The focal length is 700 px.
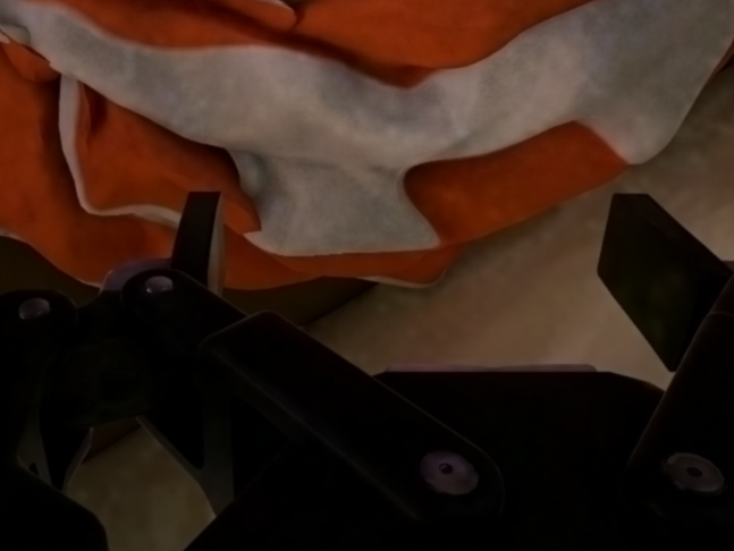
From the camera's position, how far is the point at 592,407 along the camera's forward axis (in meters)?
0.095

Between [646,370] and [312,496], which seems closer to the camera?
[312,496]

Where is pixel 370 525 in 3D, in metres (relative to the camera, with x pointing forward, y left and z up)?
(0.076, 0.000, -0.026)

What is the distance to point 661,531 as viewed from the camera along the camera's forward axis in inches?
2.98

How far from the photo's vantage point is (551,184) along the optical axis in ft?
1.179

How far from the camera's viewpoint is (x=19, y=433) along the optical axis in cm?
8.1

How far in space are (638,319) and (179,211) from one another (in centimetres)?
25.1

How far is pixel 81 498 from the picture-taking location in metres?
0.585

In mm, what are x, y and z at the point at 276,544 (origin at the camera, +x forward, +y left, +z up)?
(73, 9, -27)

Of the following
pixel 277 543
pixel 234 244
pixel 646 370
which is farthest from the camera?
pixel 234 244

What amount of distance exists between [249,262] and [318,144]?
0.473ft

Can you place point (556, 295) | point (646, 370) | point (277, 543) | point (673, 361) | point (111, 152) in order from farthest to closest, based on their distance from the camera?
point (556, 295), point (646, 370), point (111, 152), point (673, 361), point (277, 543)

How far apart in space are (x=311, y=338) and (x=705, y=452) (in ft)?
0.151

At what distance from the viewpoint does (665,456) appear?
8.0 cm

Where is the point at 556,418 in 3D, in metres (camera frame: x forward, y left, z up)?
(0.093, -0.023, -0.018)

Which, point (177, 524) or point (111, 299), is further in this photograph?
point (177, 524)

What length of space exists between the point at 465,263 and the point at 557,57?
0.252m

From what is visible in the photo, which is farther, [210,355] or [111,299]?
[111,299]

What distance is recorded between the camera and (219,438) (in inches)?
3.86

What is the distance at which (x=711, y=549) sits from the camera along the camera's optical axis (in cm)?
7.5

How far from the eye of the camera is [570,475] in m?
0.084

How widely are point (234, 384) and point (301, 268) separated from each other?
302mm

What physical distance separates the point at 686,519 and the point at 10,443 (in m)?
0.072
